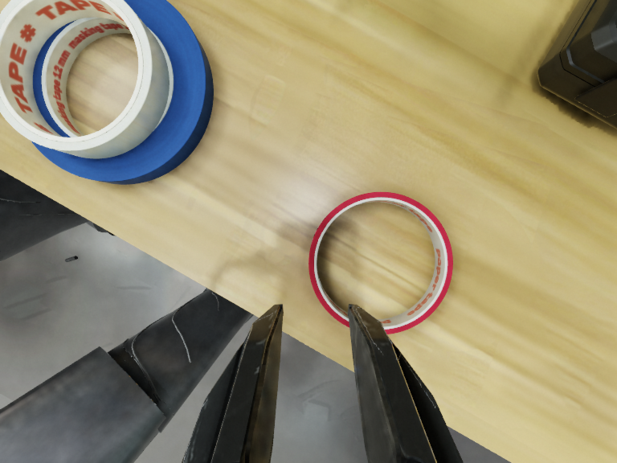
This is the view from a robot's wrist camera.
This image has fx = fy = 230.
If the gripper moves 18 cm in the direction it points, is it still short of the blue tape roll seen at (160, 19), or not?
No
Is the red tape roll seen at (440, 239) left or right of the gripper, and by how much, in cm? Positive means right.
7.5
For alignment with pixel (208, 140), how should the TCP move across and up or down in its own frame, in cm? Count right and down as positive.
(-6.8, -6.0)
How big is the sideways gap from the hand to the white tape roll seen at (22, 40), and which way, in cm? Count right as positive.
-16.3
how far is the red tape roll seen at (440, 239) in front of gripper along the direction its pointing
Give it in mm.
47
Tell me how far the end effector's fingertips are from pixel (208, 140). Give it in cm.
12.5
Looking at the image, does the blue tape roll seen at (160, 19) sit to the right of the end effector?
No
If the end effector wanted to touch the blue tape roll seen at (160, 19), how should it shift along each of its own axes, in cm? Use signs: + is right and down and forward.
(-9.0, -12.5, 10.1)
